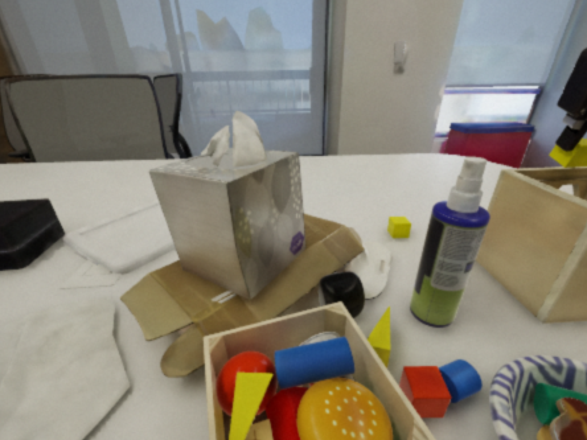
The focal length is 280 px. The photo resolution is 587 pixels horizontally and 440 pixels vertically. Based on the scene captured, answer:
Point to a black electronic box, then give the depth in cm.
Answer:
(9,229), 42.3 cm

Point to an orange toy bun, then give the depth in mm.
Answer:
(345, 420), 182 mm

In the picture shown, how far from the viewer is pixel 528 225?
335 millimetres

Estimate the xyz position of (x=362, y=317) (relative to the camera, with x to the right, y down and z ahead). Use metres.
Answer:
(0.084, 0.119, 0.333)

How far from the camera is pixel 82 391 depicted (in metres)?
0.258

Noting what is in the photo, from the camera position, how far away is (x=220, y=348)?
0.779 ft

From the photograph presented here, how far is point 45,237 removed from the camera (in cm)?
48.9

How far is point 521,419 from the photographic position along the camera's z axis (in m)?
0.225

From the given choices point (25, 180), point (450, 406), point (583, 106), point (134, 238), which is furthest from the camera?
point (25, 180)

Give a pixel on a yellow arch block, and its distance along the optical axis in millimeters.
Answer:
[585,153], 326 millimeters

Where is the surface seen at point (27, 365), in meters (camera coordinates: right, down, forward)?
(-0.267, 0.147, 0.279)

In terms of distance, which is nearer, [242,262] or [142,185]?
[242,262]

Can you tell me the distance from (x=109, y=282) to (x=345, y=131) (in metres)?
1.885

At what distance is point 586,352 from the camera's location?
28.3 centimetres

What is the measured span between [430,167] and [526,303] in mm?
612

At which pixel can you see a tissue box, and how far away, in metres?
(254, 205), 0.269 metres

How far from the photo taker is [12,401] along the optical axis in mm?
245

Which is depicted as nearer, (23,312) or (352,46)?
(23,312)

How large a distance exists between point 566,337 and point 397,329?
18.2 centimetres

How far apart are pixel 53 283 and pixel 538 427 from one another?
0.585 m

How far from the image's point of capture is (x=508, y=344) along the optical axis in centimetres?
29.4
